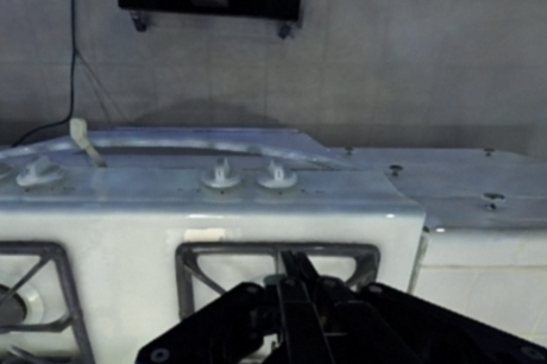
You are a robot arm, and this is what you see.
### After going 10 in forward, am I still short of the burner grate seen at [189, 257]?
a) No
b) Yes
a

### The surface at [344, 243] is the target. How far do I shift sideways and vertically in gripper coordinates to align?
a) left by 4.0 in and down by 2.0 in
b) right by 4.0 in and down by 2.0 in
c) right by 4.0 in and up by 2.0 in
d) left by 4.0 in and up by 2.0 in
b

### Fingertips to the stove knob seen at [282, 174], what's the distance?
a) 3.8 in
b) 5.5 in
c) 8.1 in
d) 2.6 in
c

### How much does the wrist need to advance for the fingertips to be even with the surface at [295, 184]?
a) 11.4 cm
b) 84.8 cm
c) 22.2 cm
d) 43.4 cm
c

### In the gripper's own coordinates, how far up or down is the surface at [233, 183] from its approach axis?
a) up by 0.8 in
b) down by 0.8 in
a

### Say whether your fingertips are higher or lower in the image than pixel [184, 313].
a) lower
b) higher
b

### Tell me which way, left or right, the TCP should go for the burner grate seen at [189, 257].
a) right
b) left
b

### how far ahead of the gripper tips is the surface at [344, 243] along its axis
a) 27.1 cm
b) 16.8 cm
b

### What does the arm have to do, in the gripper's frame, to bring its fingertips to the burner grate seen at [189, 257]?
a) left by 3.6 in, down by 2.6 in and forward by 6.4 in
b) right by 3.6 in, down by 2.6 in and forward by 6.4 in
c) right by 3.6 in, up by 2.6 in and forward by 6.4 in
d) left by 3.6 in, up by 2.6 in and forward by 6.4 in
a

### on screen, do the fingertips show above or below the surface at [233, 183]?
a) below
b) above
a

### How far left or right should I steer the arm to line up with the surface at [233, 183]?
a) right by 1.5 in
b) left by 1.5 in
b

